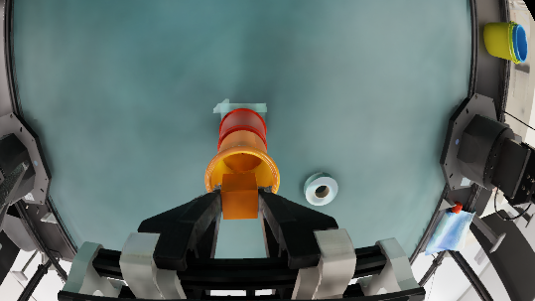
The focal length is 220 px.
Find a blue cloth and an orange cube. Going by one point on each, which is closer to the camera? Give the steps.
Blue cloth: at (458, 226), depth ≈ 37.5 cm
Orange cube: at (232, 197), depth ≈ 14.6 cm
Compare the depths: 14.6 < 37.5
Closer: orange cube
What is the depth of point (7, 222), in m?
0.774
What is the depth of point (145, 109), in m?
0.279
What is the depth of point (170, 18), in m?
0.226
